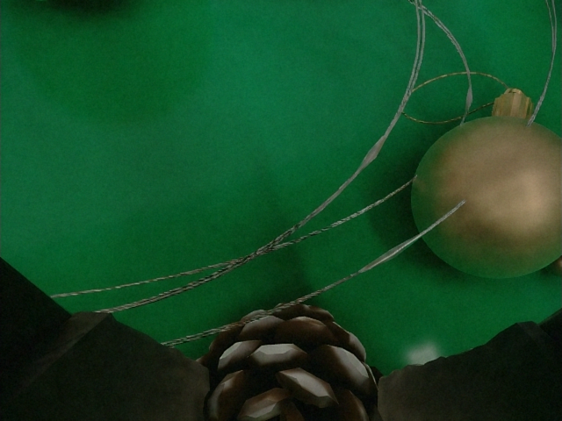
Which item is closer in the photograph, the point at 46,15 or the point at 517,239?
the point at 517,239

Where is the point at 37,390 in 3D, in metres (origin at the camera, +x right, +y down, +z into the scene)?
(-0.015, 0.011, 0.031)

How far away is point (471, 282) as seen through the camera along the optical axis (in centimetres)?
11.3

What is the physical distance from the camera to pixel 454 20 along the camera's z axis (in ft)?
0.44

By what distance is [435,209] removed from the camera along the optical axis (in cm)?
9.4

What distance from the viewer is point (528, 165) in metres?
0.09

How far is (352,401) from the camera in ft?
0.25

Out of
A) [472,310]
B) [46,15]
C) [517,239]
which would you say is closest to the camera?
[517,239]

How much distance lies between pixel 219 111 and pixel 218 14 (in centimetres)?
3.0

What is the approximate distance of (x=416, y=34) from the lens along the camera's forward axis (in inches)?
5.23

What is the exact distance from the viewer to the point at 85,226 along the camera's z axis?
115 mm

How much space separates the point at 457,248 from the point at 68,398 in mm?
76

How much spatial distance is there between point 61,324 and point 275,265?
0.249ft

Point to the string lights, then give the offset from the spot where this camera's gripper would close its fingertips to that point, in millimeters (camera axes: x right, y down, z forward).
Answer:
(376,146), offset (15, -41, -13)

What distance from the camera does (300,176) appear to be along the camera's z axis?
0.393 feet

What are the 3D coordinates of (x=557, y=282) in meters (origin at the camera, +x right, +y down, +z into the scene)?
(0.063, 0.017, 0.113)

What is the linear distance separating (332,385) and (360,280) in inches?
1.42

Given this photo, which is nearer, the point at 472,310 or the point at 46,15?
the point at 472,310
